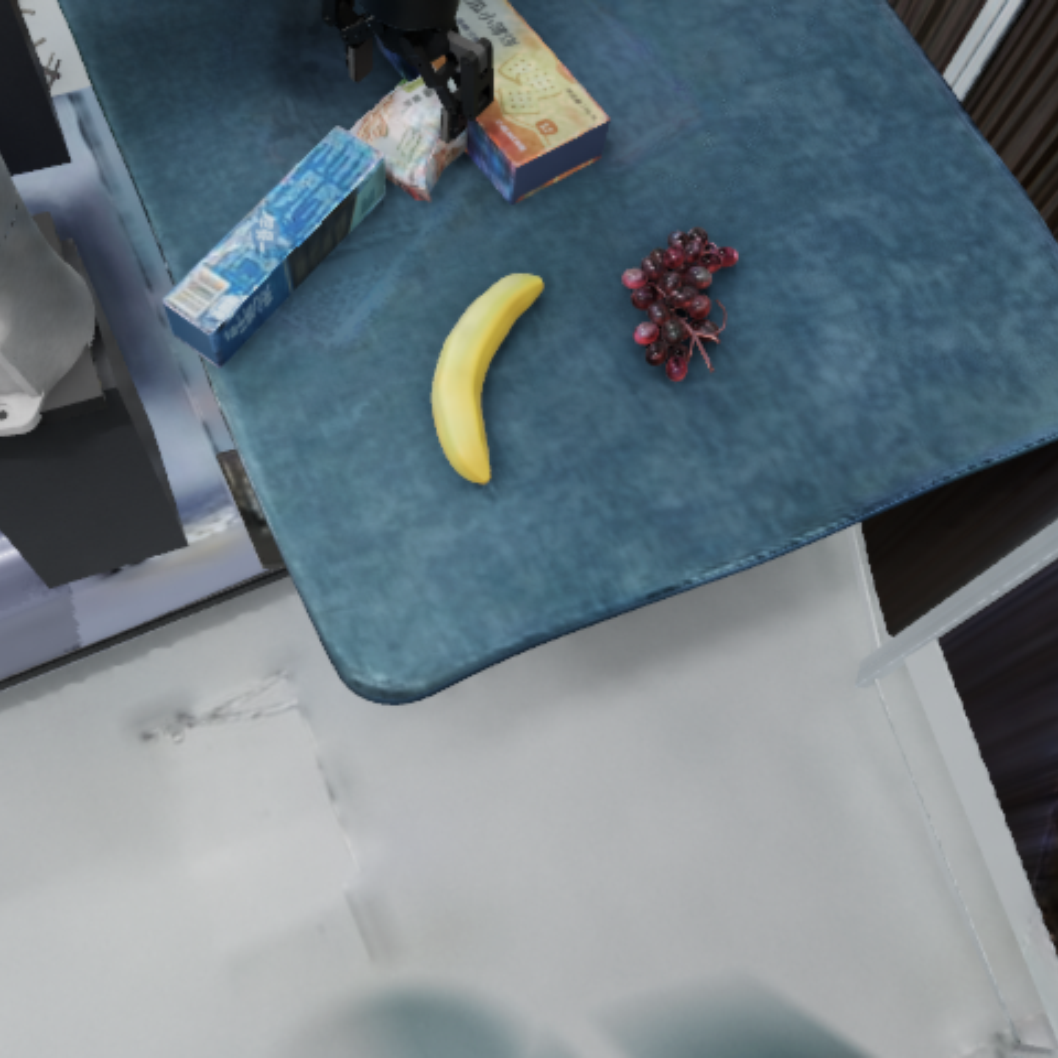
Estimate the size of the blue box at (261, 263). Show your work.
Real size ≈ 21.5 cm
Edges: (183, 342), (376, 148)
Size in pixels = √((376 − 183)² + (342 − 148)²) = 274 px
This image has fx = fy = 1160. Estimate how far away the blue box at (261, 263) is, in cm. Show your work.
Distance from the camera = focal length × real size ÷ size in pixels = 1160 × 21.5 ÷ 274 = 91.0 cm
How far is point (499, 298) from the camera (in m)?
0.895
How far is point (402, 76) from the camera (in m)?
1.006
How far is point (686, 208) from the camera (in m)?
0.986
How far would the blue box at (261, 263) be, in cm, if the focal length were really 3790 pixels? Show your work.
Distance from the camera = focal length × real size ÷ size in pixels = 3790 × 21.5 ÷ 274 = 297.4 cm
